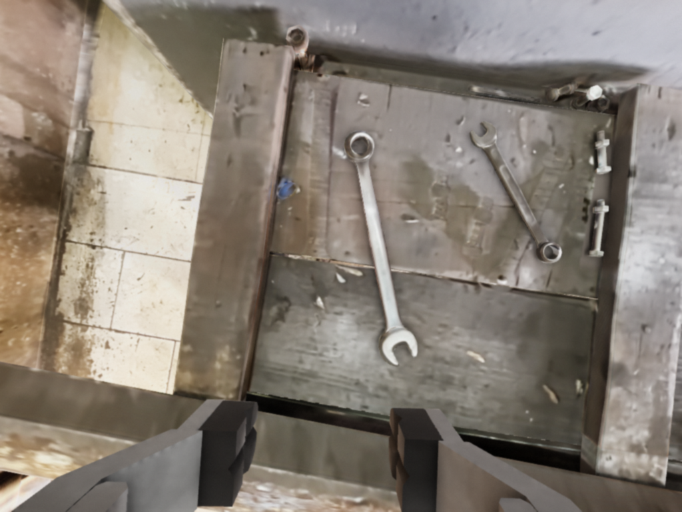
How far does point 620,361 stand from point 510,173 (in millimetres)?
215

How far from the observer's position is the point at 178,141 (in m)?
1.16

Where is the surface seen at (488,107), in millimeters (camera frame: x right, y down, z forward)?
(162, -163, 287)

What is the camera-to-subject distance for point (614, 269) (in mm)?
265

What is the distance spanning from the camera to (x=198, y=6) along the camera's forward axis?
29.2 centimetres

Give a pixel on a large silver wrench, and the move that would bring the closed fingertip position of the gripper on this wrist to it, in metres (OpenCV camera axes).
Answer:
(385,285), offset (0.053, -0.022, 0.193)

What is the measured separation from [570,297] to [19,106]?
1.73 metres

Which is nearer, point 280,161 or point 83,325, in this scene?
point 280,161

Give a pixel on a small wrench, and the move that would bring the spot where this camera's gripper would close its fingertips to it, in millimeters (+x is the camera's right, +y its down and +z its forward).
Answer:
[491,137], offset (167, -180, 198)

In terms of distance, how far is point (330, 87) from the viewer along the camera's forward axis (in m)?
0.29

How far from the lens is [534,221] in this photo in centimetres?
27.8

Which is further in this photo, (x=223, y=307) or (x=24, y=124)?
(x=24, y=124)

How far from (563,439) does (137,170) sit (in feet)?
5.08

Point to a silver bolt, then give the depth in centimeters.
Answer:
[597, 145], 27.9 centimeters

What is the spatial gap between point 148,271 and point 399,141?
4.149ft

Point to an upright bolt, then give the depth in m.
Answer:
(595, 94), 0.283 m

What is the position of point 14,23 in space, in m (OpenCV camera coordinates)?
(-1.180, -0.840, 0.947)

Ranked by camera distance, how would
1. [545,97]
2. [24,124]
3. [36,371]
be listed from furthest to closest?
[24,124]
[545,97]
[36,371]

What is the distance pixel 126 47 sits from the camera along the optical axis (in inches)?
46.31

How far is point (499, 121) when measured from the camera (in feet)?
0.94

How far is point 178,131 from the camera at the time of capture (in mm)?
1164
